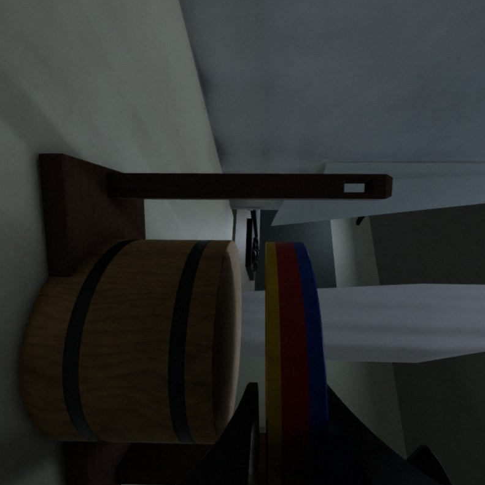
Estimate the distance between the fingertips and the keg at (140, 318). A rough figure will do. Say it as you would aloud.
eight centimetres
